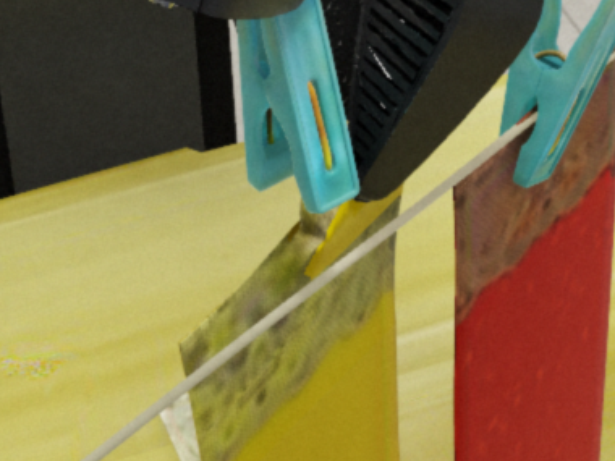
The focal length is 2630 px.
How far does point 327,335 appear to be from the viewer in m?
0.582

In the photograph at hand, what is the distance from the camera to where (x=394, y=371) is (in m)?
0.619

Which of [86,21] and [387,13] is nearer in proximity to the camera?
[387,13]

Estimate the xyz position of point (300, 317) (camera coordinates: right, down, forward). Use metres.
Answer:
(-0.002, 0.019, 0.565)

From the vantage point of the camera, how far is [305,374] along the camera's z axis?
581mm

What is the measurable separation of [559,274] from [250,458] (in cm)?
11.3

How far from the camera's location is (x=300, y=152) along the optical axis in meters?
0.524

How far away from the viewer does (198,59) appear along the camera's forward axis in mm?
1369

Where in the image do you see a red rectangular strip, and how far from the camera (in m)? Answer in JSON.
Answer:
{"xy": [510, 366], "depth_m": 0.651}

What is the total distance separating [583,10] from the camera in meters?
2.416

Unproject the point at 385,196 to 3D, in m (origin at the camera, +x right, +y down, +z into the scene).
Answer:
(0.017, -0.007, 0.558)

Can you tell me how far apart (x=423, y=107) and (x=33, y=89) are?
81.8 centimetres

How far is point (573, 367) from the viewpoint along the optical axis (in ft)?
2.251

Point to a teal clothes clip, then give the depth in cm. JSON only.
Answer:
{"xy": [284, 62], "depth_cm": 51.6}

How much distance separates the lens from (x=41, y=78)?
1338mm

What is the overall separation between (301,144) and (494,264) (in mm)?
109

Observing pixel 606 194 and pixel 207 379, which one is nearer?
pixel 207 379

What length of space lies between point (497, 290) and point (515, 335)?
0.024 metres

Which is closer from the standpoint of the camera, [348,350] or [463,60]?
[463,60]
